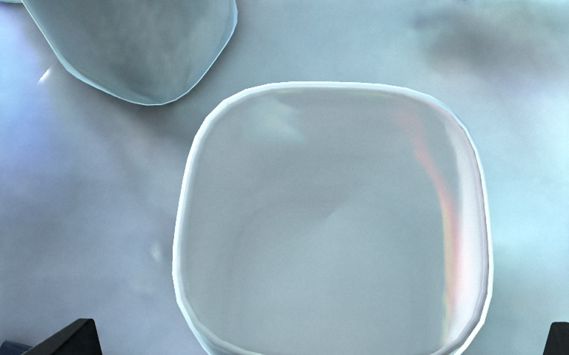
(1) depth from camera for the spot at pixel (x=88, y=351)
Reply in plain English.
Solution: Seen from the camera, the spot at pixel (x=88, y=351) lies at a depth of 0.109 m.
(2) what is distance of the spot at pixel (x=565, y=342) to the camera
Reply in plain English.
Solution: The distance between the lens and the spot at pixel (x=565, y=342) is 0.098 m.
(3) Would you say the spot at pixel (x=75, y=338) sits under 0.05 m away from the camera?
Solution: no
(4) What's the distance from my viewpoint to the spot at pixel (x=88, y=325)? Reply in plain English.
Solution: The camera's distance to the spot at pixel (x=88, y=325) comes out to 0.109 m.
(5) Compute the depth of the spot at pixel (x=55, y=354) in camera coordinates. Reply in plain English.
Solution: The camera sees the spot at pixel (x=55, y=354) at a depth of 0.095 m.
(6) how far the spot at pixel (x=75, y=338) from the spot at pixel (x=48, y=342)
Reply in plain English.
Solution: The 3D distance between the spot at pixel (x=75, y=338) and the spot at pixel (x=48, y=342) comes to 0.005 m.
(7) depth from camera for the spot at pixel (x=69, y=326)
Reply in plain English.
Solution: Along the camera's viewing axis, the spot at pixel (x=69, y=326) is 0.106 m out.
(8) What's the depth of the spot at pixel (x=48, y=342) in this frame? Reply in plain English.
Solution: Along the camera's viewing axis, the spot at pixel (x=48, y=342) is 0.099 m out.
